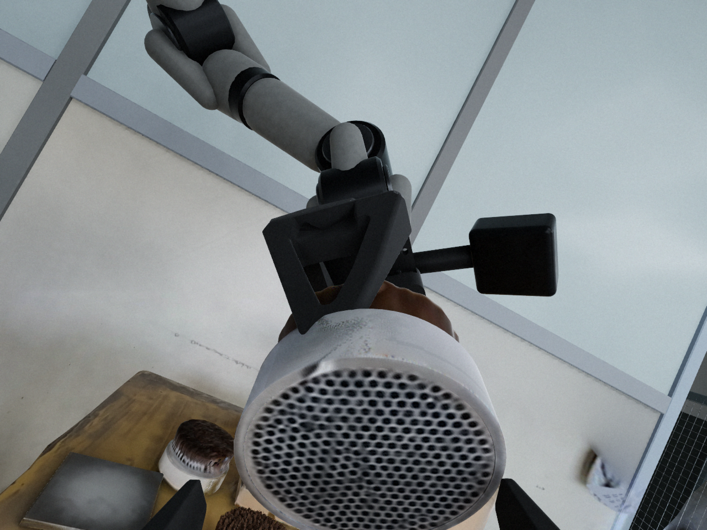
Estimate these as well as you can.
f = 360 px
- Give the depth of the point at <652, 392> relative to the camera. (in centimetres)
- approx. 117.3 centimeters
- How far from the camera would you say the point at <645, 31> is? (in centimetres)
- approx. 116.0 centimeters
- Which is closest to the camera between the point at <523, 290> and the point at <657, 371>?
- the point at <523, 290>
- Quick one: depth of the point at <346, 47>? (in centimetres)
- approx. 98.1 centimeters
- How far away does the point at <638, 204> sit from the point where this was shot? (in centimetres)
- approx. 116.7 centimeters
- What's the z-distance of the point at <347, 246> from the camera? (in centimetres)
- approx. 16.1 centimeters
